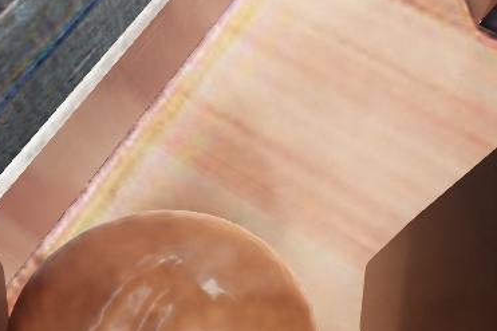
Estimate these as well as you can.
Operator: What three-part shift, in the hand's frame, reaches the spot at 243,190?
Robot: 1.1 cm to the right, 0.5 cm up, 3.3 cm forward.
